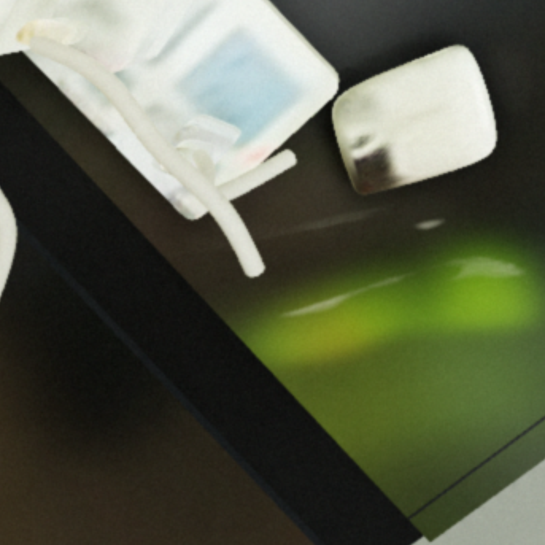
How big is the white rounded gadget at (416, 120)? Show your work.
Actual size ≈ 5.4 cm
Opposite edges: (339, 146), (489, 96)
Apparent size = √((489 - 339)² + (146 - 96)²) = 158 px
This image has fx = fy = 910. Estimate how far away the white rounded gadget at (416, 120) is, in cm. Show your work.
Depth = focal length × actual size / apparent size = 910 × 5.4 / 158 = 31.1 cm
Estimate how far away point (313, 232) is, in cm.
35.9
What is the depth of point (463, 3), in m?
0.330
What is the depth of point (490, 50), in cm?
33.2
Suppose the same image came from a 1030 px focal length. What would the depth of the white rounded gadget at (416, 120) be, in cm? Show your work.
Depth = focal length × actual size / apparent size = 1030 × 5.4 / 158 = 35.2 cm
